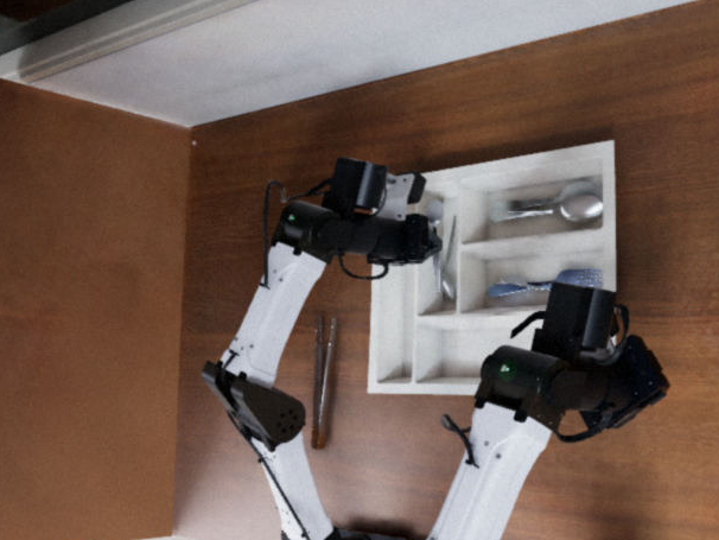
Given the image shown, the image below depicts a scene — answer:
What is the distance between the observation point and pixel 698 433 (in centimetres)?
126.1

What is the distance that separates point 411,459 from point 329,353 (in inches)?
9.50

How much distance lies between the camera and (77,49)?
1.654m

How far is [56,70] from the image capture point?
68.34 inches

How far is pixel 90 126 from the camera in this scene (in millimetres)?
1908

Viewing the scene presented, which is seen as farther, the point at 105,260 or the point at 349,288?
the point at 105,260

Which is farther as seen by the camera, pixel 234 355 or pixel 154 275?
pixel 154 275

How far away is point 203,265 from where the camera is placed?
6.583 feet

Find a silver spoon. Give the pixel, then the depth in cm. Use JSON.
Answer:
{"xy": [574, 204], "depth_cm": 139.2}

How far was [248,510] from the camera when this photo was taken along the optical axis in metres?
1.840

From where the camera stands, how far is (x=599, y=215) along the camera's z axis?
1.390 m

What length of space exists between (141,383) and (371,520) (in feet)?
1.895

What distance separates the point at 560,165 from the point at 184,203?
35.91 inches

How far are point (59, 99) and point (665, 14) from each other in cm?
106.7

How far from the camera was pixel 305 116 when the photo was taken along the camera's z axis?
1839 millimetres

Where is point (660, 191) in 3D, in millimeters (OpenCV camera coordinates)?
(391, -102, 1332)

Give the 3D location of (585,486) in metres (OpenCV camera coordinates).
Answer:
(0.302, 0.289, 1.364)

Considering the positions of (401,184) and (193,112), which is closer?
(401,184)
